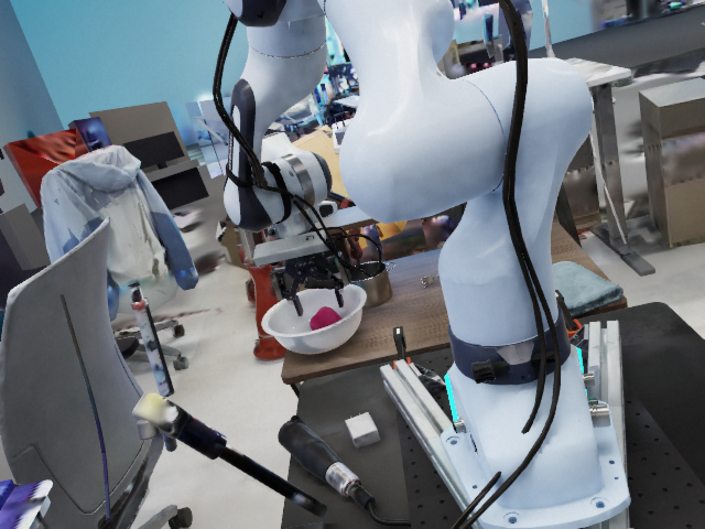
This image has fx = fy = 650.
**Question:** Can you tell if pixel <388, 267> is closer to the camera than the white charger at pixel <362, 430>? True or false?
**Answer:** false

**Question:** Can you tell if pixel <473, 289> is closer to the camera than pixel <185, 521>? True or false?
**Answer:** true

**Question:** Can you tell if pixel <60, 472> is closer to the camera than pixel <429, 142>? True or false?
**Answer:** false

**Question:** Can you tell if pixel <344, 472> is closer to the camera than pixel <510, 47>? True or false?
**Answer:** true

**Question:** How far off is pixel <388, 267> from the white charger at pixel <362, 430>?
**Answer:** 69.0 centimeters

